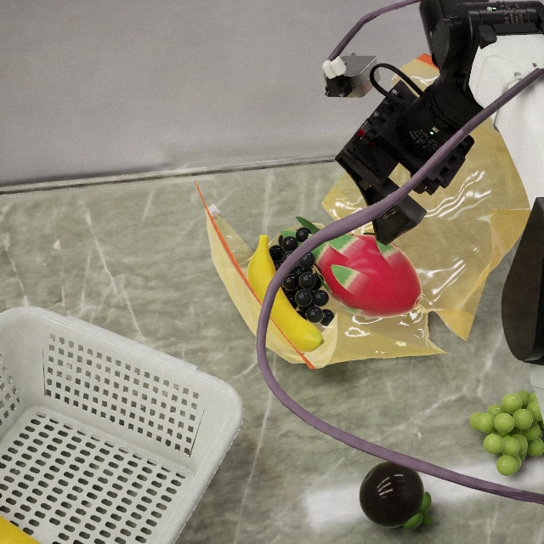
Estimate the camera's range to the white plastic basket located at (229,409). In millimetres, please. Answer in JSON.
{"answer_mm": 902}
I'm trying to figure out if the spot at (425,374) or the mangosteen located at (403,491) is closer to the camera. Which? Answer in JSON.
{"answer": "mangosteen located at (403,491)"}
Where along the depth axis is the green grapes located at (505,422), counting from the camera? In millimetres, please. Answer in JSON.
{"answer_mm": 961}
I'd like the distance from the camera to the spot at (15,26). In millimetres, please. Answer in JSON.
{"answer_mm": 1123}
